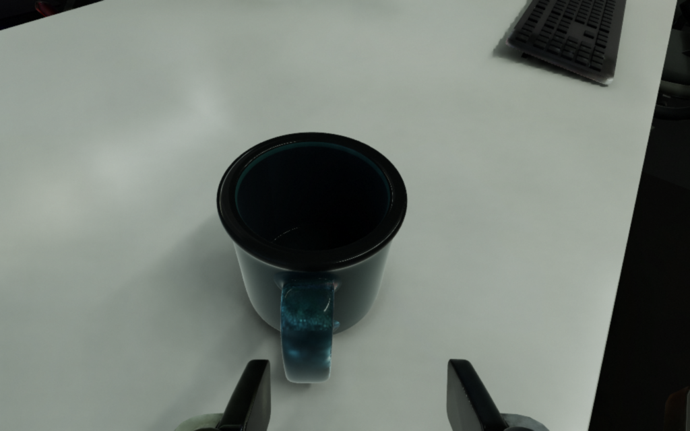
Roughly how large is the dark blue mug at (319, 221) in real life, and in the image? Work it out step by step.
Real size ≈ 12.6 cm
Endpoints: (287, 134), (357, 323)
Size in the image = √((357 - 287)² + (323 - 134)²) = 202 px
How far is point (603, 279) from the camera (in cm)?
29.3
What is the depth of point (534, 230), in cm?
32.2
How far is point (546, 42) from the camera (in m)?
0.522
